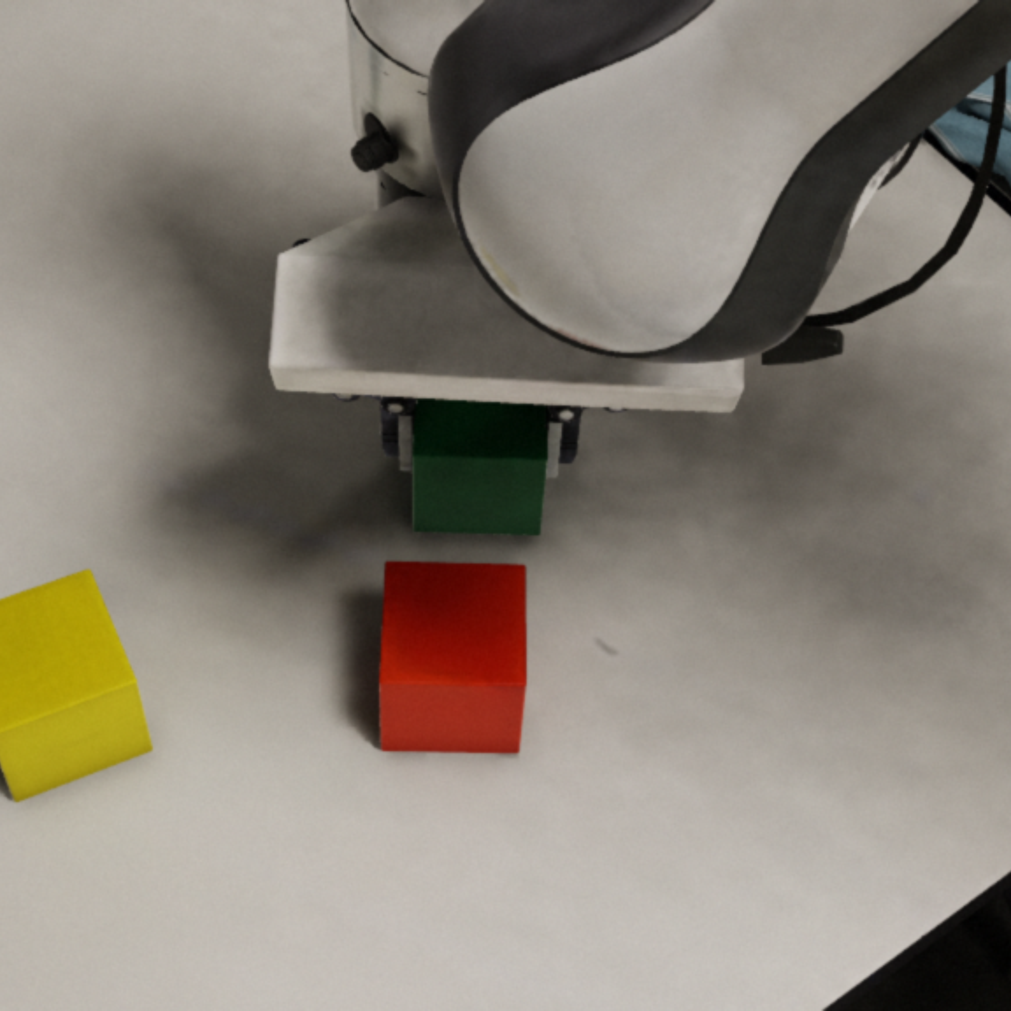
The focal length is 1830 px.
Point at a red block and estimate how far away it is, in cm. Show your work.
Position in the image: (455, 688)
Endpoints: (452, 563), (452, 752)
Apparent size = 752 - 563 = 189 px
Actual size ~ 6.8 cm
Distance = focal length * actual size / apparent size = 1830 * 6.8 / 189 = 65.8 cm
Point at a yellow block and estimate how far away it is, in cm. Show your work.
Position in the image: (55, 708)
Endpoints: (19, 592), (88, 775)
Apparent size = sqrt((88 - 19)**2 + (775 - 592)**2) = 196 px
Actual size ~ 6.8 cm
Distance = focal length * actual size / apparent size = 1830 * 6.8 / 196 = 63.5 cm
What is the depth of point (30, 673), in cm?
60.3
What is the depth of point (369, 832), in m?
0.633
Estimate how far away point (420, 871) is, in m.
0.626
